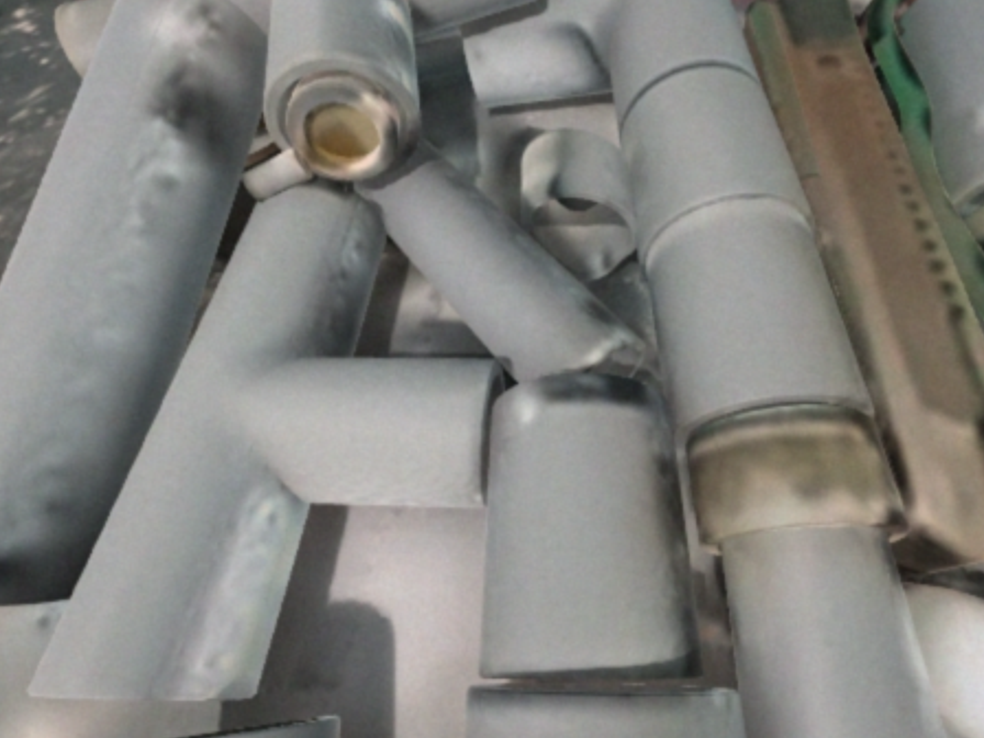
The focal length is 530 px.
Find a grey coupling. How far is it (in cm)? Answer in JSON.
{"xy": [605, 587], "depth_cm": 5.8}
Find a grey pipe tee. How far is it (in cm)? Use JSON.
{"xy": [273, 359], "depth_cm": 8.1}
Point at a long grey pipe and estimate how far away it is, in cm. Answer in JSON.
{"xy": [172, 159], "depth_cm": 8.6}
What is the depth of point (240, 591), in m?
0.069
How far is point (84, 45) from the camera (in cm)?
10.9
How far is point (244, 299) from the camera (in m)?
0.085
